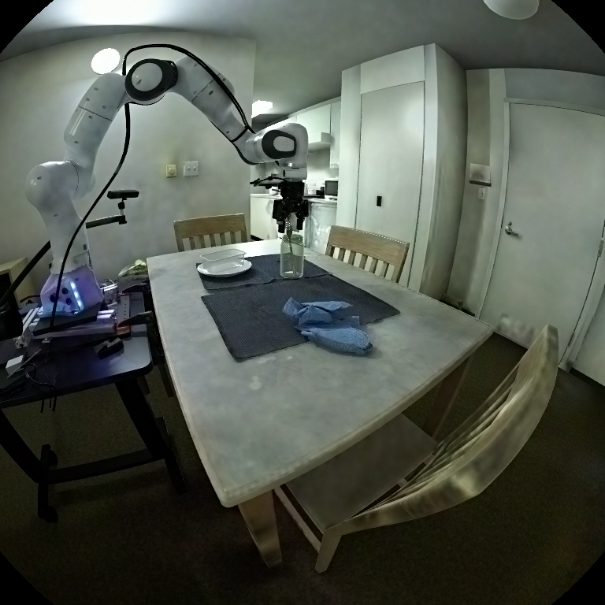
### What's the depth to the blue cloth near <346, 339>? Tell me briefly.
About 519 millimeters.

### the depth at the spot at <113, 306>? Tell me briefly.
About 680 millimeters from the camera.

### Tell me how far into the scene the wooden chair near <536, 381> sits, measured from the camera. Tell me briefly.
About 226 millimeters from the camera.

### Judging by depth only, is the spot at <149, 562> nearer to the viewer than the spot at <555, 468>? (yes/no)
Yes.

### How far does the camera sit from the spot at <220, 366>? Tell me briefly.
I'd say 463 millimeters.

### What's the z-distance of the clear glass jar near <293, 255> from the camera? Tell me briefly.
852 millimeters.

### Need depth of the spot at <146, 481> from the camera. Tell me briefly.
Maybe 831 millimeters.

